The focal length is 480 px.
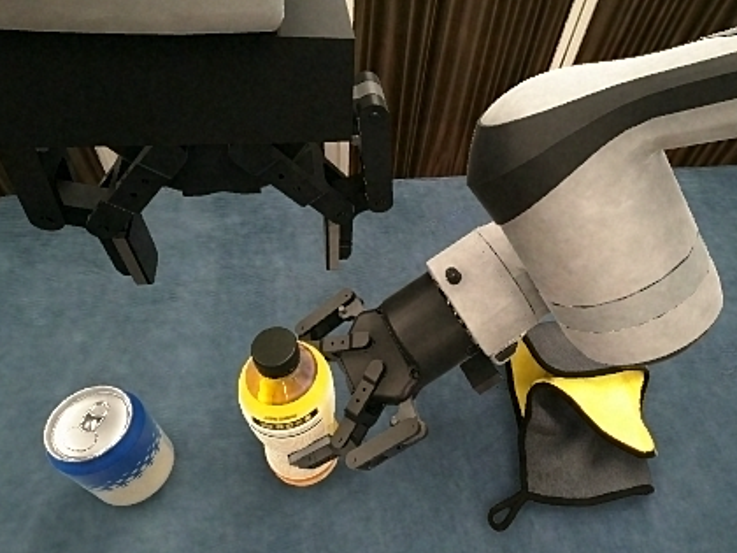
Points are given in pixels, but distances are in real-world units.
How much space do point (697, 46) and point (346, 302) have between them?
29.9 cm

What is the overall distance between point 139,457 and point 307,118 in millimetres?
375

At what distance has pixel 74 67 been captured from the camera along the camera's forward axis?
9.3 cm

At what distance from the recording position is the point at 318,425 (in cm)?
35.4

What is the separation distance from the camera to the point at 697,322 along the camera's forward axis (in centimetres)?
23.9

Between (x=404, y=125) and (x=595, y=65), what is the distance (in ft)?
2.85

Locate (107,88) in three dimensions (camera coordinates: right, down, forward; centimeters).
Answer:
(-5.0, -3.7, 9.7)

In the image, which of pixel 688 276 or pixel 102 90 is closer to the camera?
pixel 102 90

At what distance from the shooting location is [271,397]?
0.32m

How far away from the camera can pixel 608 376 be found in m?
0.51

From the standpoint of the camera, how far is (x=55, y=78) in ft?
0.31

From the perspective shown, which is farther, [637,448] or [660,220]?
[637,448]

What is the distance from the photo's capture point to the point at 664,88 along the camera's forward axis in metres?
0.18

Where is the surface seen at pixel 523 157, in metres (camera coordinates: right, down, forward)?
(0.074, -0.056, 0.216)

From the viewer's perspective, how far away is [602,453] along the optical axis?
1.528ft

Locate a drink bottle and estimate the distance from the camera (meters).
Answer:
[272,411], 0.325 meters

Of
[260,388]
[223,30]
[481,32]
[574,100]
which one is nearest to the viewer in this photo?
[223,30]

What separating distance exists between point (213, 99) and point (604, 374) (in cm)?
49.8
